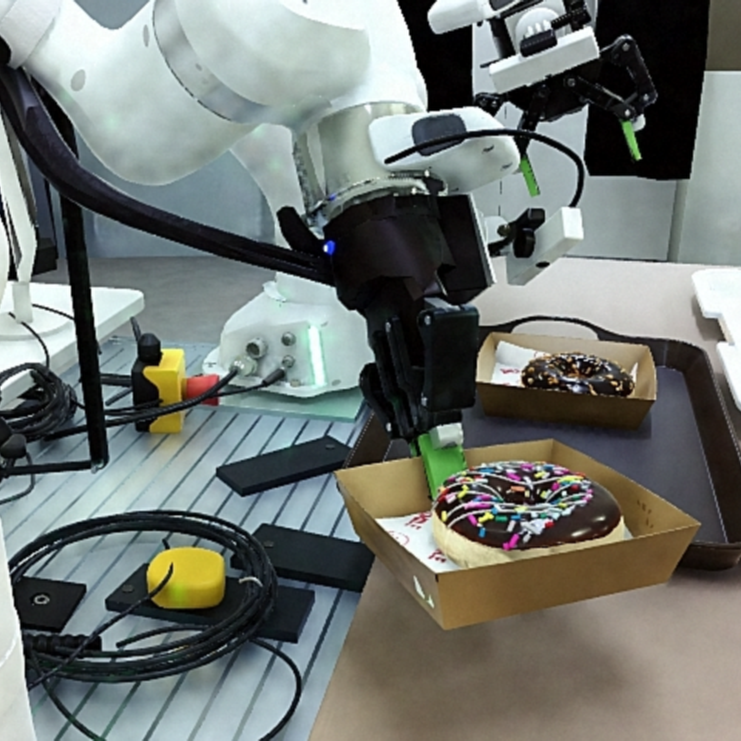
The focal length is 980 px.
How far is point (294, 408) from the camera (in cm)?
117.8
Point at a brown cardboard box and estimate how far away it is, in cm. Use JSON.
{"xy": [646, 511], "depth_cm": 50.3}
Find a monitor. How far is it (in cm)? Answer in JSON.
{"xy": [40, 323], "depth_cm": 135.2}
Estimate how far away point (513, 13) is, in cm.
79.6
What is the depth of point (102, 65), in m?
0.580
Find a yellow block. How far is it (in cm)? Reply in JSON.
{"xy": [192, 587], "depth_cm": 77.7}
